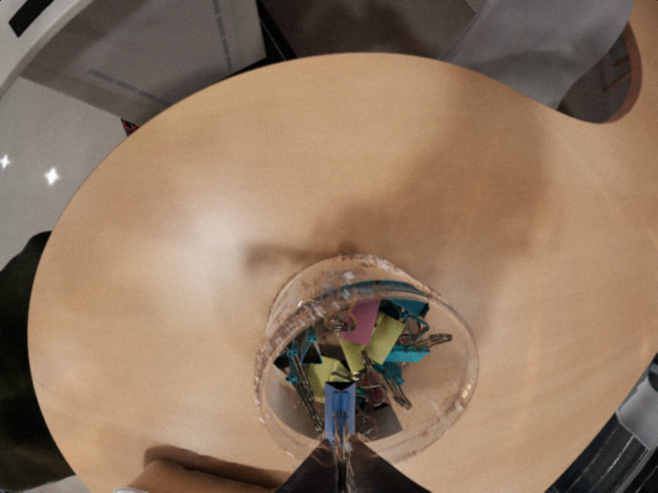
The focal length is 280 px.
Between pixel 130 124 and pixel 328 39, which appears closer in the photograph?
pixel 130 124

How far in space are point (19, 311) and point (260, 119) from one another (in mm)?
610

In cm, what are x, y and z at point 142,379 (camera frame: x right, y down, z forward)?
(-13.7, 9.8, 16.0)

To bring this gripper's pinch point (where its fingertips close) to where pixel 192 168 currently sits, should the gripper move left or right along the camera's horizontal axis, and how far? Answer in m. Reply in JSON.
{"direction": "left", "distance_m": 0.081}

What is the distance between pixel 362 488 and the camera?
37 millimetres

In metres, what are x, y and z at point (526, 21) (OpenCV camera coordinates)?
(0.284, -0.323, 0.242)

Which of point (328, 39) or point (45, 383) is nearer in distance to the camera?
point (45, 383)

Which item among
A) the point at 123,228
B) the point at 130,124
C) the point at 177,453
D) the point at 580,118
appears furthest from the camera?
the point at 580,118

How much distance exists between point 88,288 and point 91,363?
2.62 inches

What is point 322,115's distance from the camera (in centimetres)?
14.8

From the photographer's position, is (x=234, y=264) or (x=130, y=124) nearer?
(x=234, y=264)

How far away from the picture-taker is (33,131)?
706 mm

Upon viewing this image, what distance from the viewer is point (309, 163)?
0.151 m

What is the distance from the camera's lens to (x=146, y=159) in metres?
0.140

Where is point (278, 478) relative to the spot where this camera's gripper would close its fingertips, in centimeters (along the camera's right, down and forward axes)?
(-4.8, 14.9, 12.1)

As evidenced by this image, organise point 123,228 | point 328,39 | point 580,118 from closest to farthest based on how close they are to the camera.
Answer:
point 123,228 < point 328,39 < point 580,118

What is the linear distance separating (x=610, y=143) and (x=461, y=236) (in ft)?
0.757

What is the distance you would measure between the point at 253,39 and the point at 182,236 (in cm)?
65.7

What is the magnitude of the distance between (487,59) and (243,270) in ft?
1.632

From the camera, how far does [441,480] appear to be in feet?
0.692

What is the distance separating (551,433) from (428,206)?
35.8 cm

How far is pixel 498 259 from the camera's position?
0.571ft

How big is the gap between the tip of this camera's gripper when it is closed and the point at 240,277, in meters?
0.112

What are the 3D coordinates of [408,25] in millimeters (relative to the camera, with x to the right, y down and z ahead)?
(308, -862, 835)

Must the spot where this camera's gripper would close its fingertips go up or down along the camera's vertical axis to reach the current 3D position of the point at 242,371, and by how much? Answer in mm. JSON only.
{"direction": "down", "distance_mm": 28}

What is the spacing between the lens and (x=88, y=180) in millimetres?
136

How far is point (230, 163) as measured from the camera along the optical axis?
147mm
